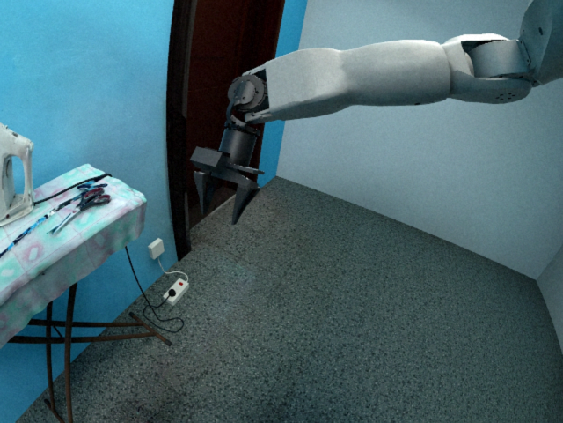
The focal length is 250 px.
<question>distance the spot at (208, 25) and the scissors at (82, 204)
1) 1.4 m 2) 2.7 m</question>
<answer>1)</answer>
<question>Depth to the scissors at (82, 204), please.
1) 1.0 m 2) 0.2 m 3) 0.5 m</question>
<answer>3)</answer>
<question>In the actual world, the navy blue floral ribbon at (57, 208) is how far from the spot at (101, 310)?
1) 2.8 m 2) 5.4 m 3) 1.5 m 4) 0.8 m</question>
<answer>4)</answer>
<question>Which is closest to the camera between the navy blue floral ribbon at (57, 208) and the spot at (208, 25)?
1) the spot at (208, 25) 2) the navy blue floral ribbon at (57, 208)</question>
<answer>2)</answer>
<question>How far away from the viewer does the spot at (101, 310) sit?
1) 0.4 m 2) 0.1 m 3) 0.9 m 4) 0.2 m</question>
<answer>3)</answer>
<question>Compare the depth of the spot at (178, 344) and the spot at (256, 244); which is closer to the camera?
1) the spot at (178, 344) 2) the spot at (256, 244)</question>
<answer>1)</answer>
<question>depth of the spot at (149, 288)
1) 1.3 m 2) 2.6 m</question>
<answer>1)</answer>
